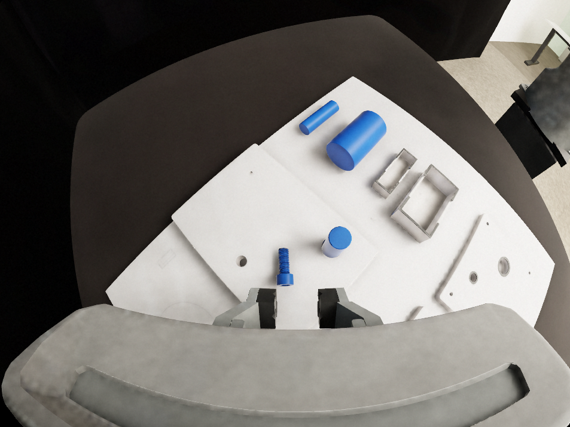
The straight-line distance between the gripper tips and the thin blue battery seen at (x=313, y=122) is 17.1 cm.
The large blue battery seen at (x=358, y=141) lies at roughly 20.8 cm from the camera.
Pointing the fingers straight at the large blue battery seen at (x=358, y=141) calls for a shift of 5.5 cm right and 9.5 cm up.
The camera sees the blue cylinder seen at (x=336, y=246) at a depth of 15.5 cm.
In the comparison of the small blue fastener seen at (x=288, y=277) and pixel (x=398, y=137), the gripper's nearest is the small blue fastener seen at (x=288, y=277).
The end effector points straight at the blue cylinder seen at (x=336, y=246) after shifting 2.6 cm right and 2.3 cm up.
To aim the arm at pixel (x=307, y=213), jog it 0.9 cm right and 3.3 cm up.
